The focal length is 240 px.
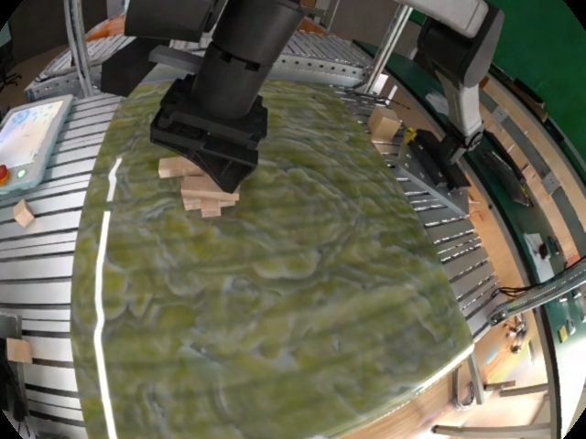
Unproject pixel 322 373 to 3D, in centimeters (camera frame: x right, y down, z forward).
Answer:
(3.6, 18.8, 25.0)

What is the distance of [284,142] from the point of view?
457 millimetres

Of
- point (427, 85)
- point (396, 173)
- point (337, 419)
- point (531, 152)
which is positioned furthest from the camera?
point (427, 85)

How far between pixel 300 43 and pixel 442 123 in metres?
0.632

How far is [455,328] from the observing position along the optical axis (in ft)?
1.030

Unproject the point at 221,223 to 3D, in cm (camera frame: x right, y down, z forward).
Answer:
(-10.2, 0.6, 33.1)

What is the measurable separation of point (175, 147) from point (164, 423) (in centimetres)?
29.5

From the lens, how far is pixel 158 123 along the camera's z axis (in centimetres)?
16.0

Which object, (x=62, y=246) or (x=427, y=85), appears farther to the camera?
(x=427, y=85)

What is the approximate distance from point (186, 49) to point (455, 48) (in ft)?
2.035

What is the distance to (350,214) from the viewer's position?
395mm

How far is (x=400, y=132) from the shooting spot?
614 millimetres

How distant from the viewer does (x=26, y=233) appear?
0.223 meters

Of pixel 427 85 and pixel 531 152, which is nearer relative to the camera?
pixel 531 152

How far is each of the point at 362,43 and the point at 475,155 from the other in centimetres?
108.8

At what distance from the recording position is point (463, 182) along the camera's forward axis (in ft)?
1.544

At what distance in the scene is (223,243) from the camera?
31.5cm
